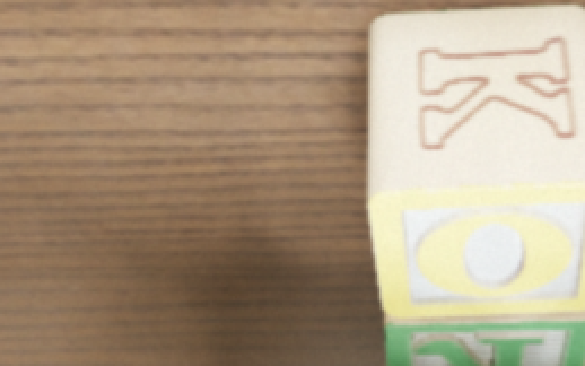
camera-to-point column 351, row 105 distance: 16.4 cm.
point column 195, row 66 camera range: 16.0 cm.
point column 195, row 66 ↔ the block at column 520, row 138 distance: 5.1 cm.
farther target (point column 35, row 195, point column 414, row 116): Point column 35, row 195.
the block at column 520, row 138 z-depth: 13.2 cm.
